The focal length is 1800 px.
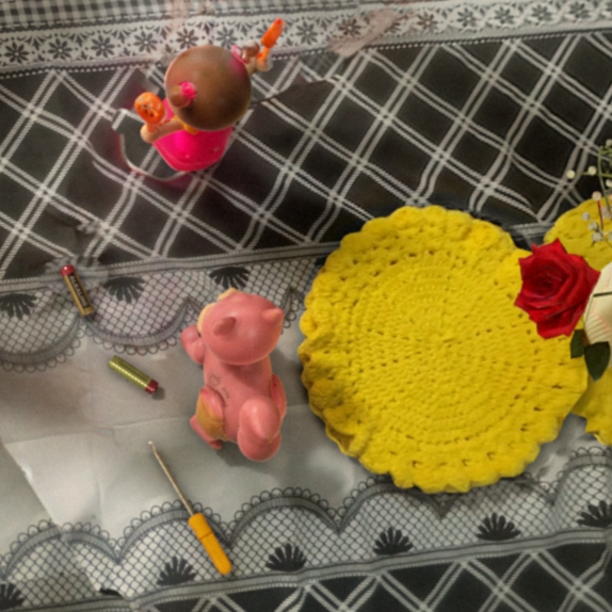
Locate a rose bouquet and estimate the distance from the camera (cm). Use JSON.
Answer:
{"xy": [549, 283], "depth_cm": 161.2}

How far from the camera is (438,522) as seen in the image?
5.585 ft

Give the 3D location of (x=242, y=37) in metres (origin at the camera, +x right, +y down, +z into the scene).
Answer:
(-0.063, -0.266, 1.789)

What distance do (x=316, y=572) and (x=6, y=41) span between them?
58.4 cm

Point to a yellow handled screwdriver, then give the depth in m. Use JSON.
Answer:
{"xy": [196, 520], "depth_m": 1.642}

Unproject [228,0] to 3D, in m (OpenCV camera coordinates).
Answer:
(-0.077, -0.304, 1.797)

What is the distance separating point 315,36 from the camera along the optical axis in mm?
1806

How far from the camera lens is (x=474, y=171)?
1804 millimetres

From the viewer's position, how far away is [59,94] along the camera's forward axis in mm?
1735

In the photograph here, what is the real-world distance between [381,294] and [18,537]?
0.41 meters

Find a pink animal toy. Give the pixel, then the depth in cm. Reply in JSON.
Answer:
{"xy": [255, 326], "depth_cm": 156.9}

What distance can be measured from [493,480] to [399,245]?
24.5 centimetres

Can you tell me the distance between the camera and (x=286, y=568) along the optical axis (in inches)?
65.43

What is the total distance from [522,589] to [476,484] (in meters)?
0.11

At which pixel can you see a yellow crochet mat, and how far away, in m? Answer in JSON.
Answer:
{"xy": [393, 380], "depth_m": 1.720}

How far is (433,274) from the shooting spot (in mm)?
1754

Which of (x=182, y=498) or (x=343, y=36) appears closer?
(x=182, y=498)

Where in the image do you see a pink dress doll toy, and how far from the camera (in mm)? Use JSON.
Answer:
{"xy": [205, 80], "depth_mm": 1593}

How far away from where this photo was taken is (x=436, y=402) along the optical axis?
1722 millimetres

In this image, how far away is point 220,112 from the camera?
160.5cm

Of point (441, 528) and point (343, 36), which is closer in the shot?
point (441, 528)
